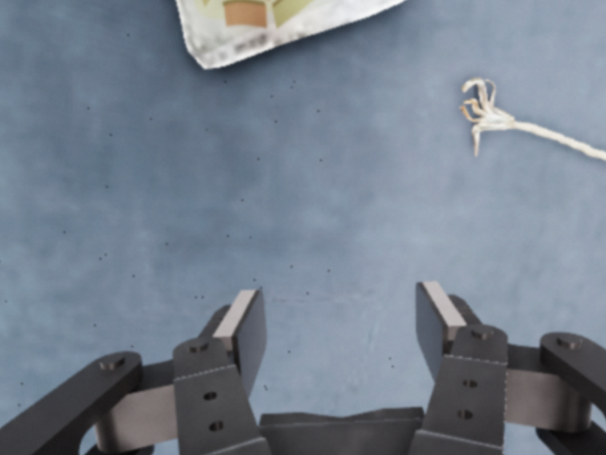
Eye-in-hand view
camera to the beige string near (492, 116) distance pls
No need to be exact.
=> 22 centimetres
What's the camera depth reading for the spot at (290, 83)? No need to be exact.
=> 22 centimetres
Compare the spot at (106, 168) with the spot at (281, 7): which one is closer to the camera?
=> the spot at (281, 7)
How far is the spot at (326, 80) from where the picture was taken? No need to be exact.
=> 22 centimetres
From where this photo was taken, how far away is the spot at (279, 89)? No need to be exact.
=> 23 centimetres
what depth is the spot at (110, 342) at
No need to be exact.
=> 27 centimetres
